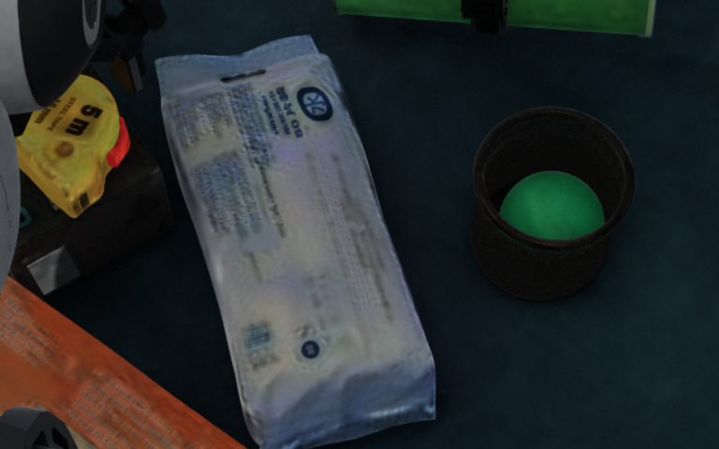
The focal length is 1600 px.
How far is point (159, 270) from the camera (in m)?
0.977
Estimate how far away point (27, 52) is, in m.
0.610
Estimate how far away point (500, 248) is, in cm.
92.8
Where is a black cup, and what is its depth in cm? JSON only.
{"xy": [569, 274], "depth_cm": 93.7}
